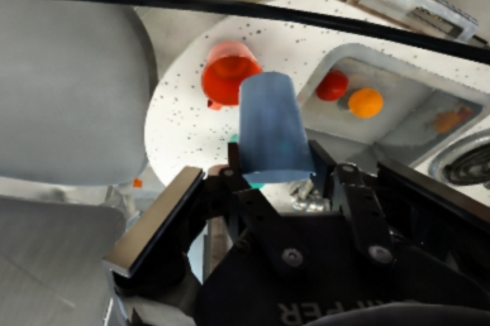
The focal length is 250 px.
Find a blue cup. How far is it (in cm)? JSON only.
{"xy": [265, 163], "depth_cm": 13.6}
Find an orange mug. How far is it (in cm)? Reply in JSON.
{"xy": [227, 60], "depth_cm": 25.6}
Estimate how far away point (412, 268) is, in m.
0.073
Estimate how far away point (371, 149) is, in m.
0.444
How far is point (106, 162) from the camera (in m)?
0.501
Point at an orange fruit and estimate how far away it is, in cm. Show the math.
Location: (372, 102)
Endpoints: (365, 88), (365, 117)
Apparent span = 117 - 88 = 29 px
Real span: about 4.1 cm
Depth = focal length * real span / apparent span = 250 * 4.1 / 29 = 35.3 cm
